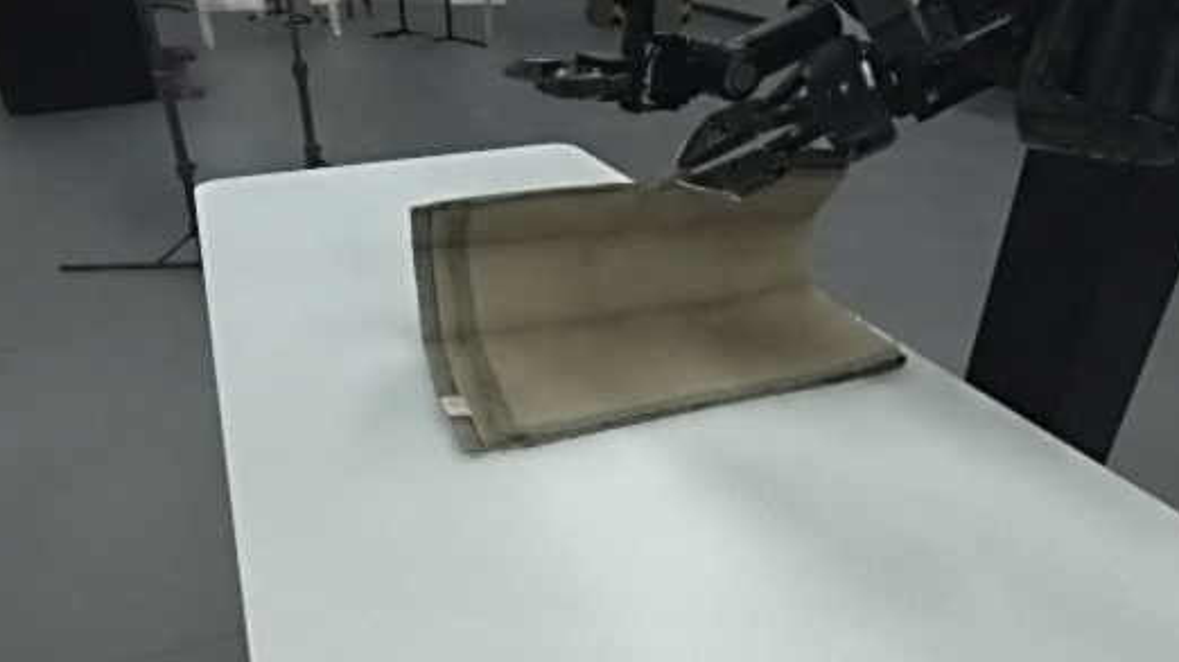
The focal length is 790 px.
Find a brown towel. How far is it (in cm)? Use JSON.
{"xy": [665, 308], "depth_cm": 80.5}
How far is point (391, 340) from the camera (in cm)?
75.2
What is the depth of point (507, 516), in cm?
54.0
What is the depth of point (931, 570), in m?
0.50
